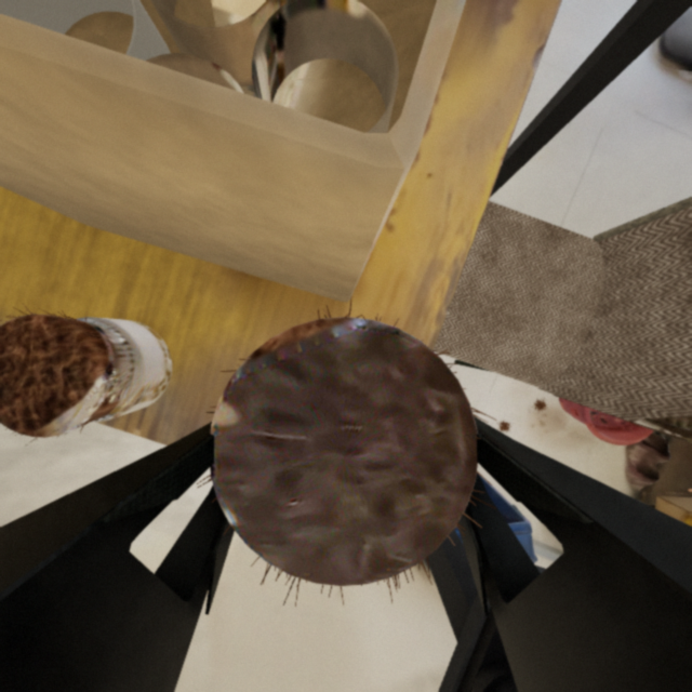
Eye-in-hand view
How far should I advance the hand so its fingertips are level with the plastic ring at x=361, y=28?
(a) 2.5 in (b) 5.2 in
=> b
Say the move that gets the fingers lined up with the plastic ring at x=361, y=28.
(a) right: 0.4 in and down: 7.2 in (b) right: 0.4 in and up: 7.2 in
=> b
